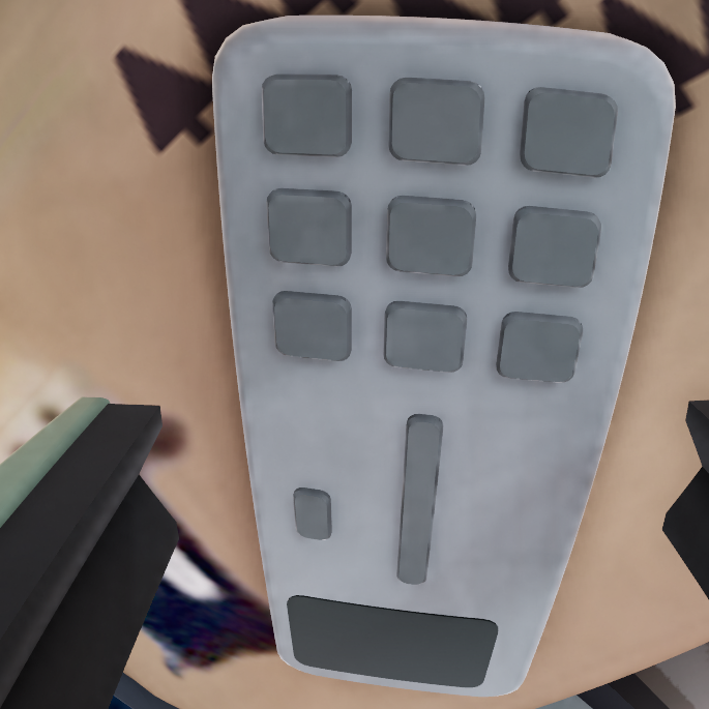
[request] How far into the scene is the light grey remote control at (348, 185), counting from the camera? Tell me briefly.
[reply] That's 0.086 m.
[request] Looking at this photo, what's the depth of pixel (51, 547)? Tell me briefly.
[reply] 0.053 m.
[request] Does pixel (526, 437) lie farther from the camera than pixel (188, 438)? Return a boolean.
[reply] False
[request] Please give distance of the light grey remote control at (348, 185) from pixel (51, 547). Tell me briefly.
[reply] Close to 0.058 m.
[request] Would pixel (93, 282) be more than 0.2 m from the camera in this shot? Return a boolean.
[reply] False
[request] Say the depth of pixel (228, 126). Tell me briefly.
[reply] Depth: 0.085 m.
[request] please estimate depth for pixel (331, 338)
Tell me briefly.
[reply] Estimated at 0.098 m.
